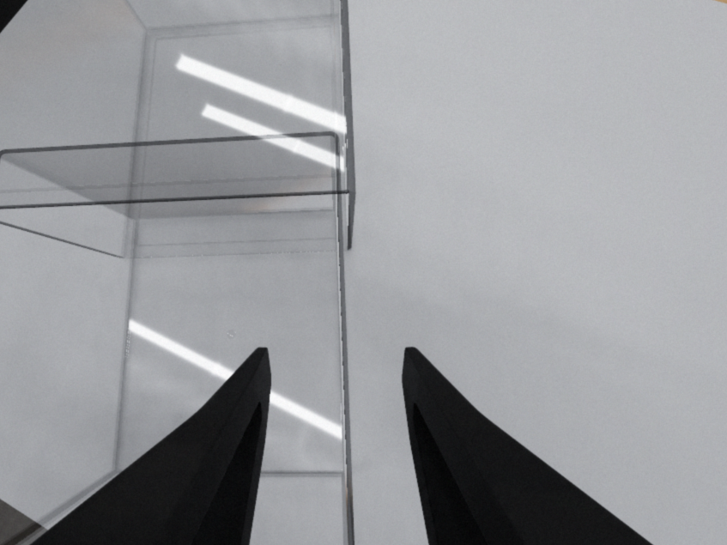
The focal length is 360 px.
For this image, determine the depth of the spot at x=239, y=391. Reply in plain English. The estimated depth of the spot at x=239, y=391 from the camera is 7.9 cm.
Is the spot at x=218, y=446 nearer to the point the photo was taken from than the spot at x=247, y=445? yes
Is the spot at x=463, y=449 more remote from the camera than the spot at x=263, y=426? no
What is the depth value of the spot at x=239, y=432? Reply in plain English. The distance between the lens and the spot at x=239, y=432 is 7.6 cm.
